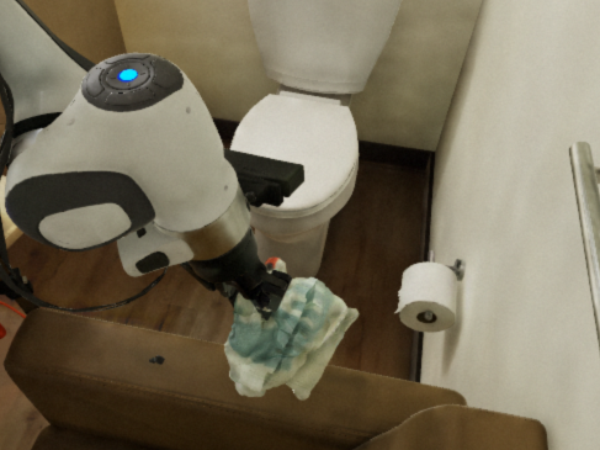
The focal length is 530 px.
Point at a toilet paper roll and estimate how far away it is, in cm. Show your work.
Pixel: (428, 286)
Edge pixels: (424, 331), (427, 262)
Size in the image = sqrt((427 - 424)**2 + (331 - 262)**2) = 69 px
Actual size ~ 15.0 cm
Depth = focal length * actual size / size in the image = 530 * 15.0 / 69 = 115.2 cm
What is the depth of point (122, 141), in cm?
38.2
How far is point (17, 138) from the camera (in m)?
0.426
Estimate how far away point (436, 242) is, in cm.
160.7
